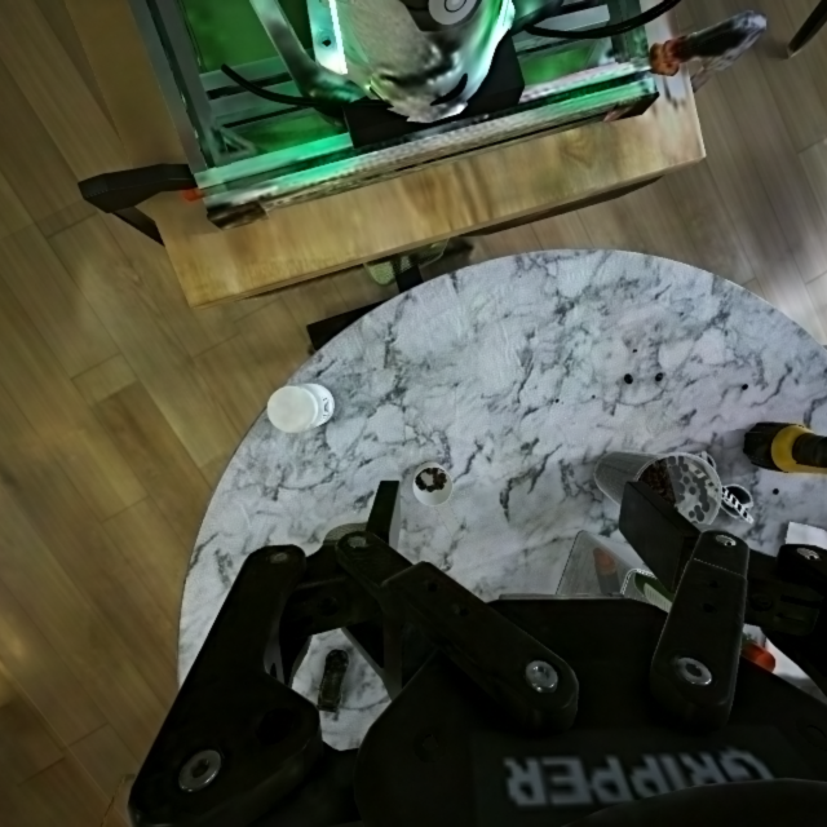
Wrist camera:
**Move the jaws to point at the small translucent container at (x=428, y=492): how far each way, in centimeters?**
Aligning the claw with the small translucent container at (x=428, y=492) in the tool frame takes 3.7 centimeters to the left and 16.6 centimeters down.

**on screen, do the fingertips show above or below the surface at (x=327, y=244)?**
In the camera image, the fingertips are below the surface at (x=327, y=244).

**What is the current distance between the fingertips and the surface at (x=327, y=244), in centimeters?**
Distance from the fingertips to the surface at (x=327, y=244): 36.8 centimeters.

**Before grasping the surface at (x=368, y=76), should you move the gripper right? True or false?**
False

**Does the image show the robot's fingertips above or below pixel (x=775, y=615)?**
In the image, the robot's fingertips are above pixel (x=775, y=615).

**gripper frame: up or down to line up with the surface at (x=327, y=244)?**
In the gripper frame, the vertical direction toward the surface at (x=327, y=244) is up.

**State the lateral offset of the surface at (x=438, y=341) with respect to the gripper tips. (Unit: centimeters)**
The left/right displacement of the surface at (x=438, y=341) relative to the tool tip is 2.1 centimeters to the left.

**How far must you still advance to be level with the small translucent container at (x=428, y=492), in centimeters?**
The small translucent container at (x=428, y=492) lies ahead of the gripper tips, along the gripper axis, by 31.9 centimeters.

